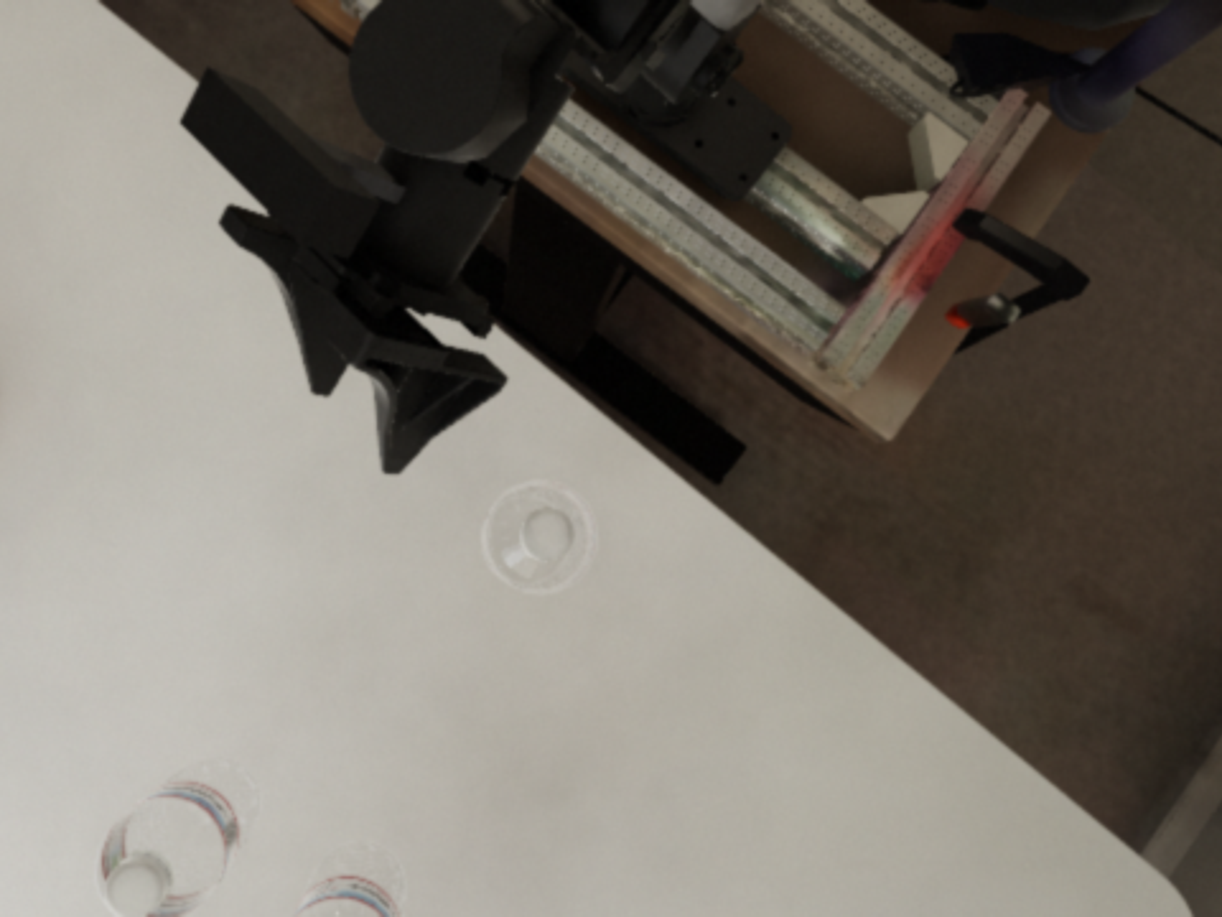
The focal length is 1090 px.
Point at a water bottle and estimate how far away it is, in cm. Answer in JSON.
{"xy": [204, 818], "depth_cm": 58.3}
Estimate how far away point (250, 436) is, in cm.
75.0
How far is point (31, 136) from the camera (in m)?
0.754
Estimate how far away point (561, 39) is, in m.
0.417
